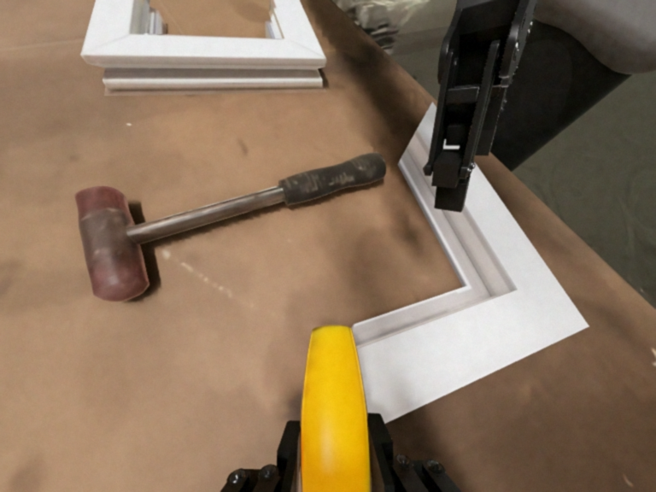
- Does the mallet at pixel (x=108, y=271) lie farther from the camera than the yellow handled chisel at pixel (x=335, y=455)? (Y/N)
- Y
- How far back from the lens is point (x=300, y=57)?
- 27.2 cm
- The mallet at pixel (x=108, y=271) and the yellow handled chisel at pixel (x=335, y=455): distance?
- 17.8 cm
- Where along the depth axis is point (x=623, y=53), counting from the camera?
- 20.6 cm
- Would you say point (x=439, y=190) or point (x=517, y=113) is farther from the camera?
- Point (x=517, y=113)
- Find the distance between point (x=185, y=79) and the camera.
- 26.3 cm
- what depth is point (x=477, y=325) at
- 16.6 cm
